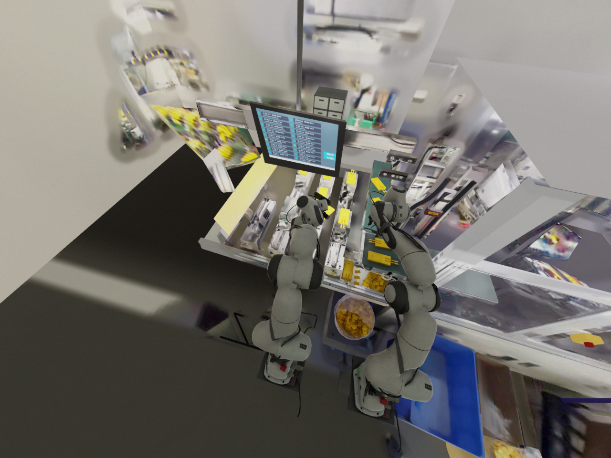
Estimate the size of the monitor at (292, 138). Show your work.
True size ≈ 59.8 cm
Opposite edges: (256, 131), (342, 149)
Size in pixels = √((342 - 256)² + (149 - 131)²) = 88 px
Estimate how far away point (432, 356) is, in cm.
140.4
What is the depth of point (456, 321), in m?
1.241
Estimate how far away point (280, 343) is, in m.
0.798
